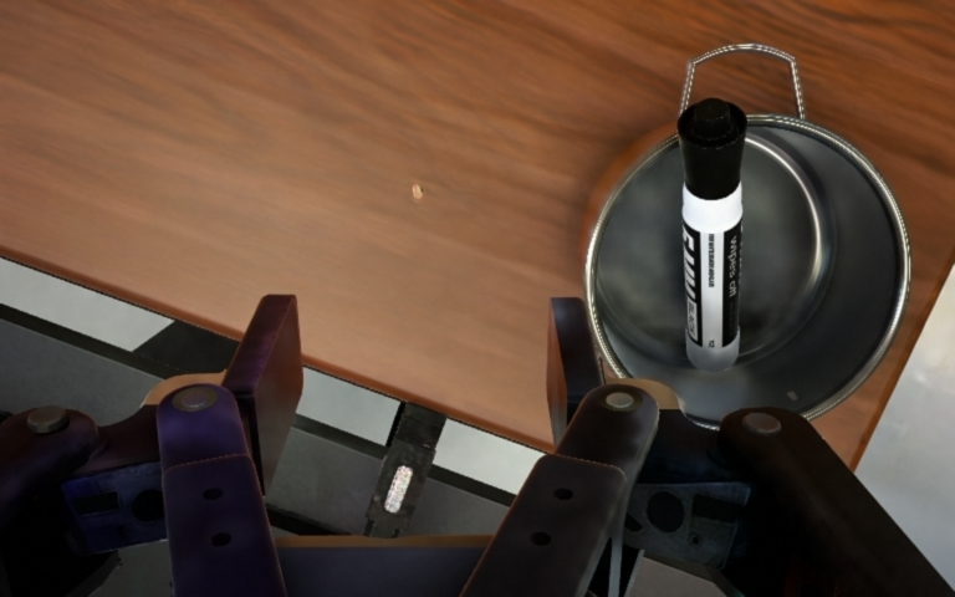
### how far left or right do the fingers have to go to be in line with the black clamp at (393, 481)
left by 0.020 metres

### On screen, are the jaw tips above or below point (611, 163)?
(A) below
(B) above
(A) below

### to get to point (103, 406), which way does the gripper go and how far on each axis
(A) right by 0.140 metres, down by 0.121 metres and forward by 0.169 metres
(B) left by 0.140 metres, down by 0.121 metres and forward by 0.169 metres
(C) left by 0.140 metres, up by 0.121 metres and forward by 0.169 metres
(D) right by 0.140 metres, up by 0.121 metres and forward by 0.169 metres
(B) left by 0.140 metres, down by 0.121 metres and forward by 0.169 metres

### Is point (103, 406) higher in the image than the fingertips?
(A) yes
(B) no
(B) no

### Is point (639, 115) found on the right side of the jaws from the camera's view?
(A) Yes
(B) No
(A) Yes

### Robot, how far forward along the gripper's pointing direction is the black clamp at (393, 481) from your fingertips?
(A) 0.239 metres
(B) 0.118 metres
(B) 0.118 metres

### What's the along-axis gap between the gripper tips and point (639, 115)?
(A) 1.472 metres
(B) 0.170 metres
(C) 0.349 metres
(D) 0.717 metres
(B) 0.170 metres

